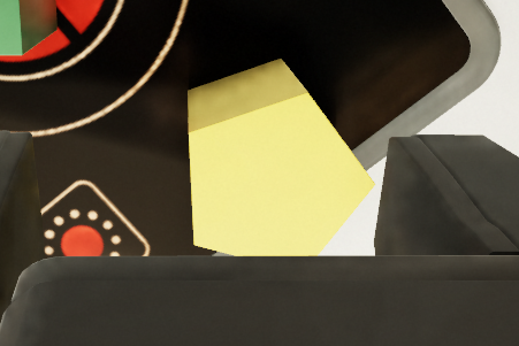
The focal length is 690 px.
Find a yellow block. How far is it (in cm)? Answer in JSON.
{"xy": [245, 143], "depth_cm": 13.9}
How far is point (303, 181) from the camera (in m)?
0.14
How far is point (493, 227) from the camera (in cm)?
7.3
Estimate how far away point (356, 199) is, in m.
0.14
